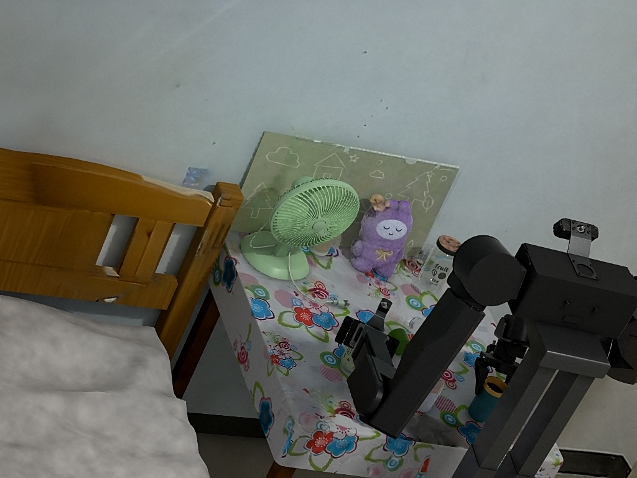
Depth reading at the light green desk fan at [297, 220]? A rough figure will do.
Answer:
That's 4.2 m.
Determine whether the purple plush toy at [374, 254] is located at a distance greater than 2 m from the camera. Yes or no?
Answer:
yes
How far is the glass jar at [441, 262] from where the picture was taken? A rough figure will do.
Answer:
4.6 m or so.
